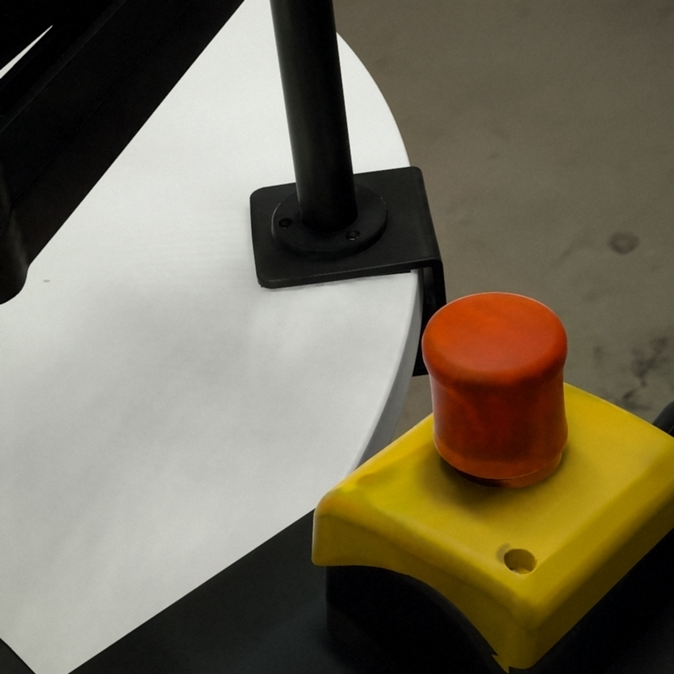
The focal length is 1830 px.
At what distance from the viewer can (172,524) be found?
2.419 feet

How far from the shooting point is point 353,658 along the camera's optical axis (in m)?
0.525

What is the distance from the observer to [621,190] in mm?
2070

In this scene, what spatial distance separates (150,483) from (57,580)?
6.1 cm

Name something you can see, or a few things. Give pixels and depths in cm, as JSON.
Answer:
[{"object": "red emergency stop button", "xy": [485, 428], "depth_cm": 47.4}]

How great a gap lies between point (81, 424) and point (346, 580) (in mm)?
301

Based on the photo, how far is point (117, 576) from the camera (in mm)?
718

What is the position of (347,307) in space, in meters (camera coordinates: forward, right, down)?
(0.832, 0.005, -0.014)

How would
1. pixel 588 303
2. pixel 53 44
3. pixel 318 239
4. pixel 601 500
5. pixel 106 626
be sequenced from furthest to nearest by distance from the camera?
pixel 588 303 > pixel 318 239 > pixel 106 626 > pixel 53 44 > pixel 601 500

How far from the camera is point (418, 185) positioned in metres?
0.888

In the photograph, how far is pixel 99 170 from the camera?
63.2cm

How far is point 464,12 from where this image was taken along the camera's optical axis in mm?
2411

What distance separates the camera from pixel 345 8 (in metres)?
2.454

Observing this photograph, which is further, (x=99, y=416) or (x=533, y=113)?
(x=533, y=113)

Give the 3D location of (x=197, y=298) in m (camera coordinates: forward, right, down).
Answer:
(0.848, -0.065, -0.018)

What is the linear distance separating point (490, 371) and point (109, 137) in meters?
0.223

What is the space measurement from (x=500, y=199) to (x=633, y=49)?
351 mm

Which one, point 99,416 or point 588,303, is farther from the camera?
point 588,303
